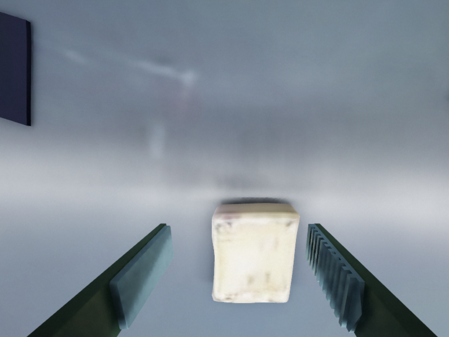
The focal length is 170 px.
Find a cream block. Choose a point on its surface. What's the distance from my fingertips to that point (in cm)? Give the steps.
Where the fingertips would meet: pixel (240, 242), depth ~ 10.9 cm
Cream block: pixel (247, 272), depth ~ 15.7 cm
Ahead = object depth - fingertip depth = 15.7 - 10.9 = 4.8 cm
Right of the fingertips ~ 0.5 cm
Down from the fingertips ~ 4.2 cm
Straight-line distance = sqrt(ahead**2 + right**2 + down**2) = sqrt(4.8**2 + 0.5**2 + 4.2**2) = 6.4 cm
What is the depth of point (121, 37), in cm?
13.4
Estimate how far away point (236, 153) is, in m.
0.156
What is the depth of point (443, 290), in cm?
19.1
